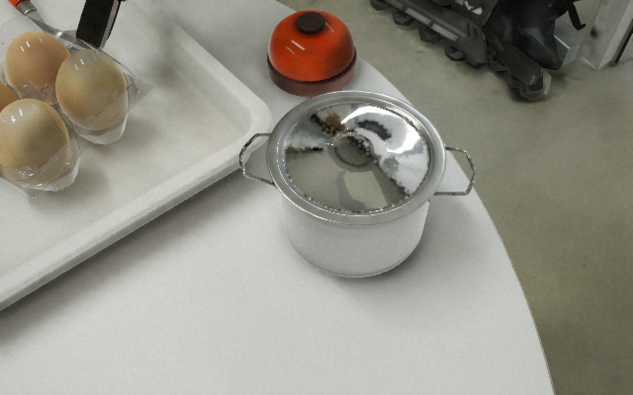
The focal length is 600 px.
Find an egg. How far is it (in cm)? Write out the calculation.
Position in the image: (106, 82)
Edge pixels: (96, 66), (110, 86)
Span in the image = sqrt((110 - 96)^2 + (86 - 66)^2) = 24 px
Real span ≈ 1.5 cm
Distance = focal length * real span / span in the image = 600 * 1.5 / 24 = 37.5 cm
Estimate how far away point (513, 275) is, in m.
0.36
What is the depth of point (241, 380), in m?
0.33
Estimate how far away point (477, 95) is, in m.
1.45
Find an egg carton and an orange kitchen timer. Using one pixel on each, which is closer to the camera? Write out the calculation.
Egg carton: pixel (53, 65), depth ≈ 36.6 cm
Orange kitchen timer: pixel (313, 63), depth ≈ 43.2 cm
Comparison: 36.6 < 43.2
Answer: egg carton
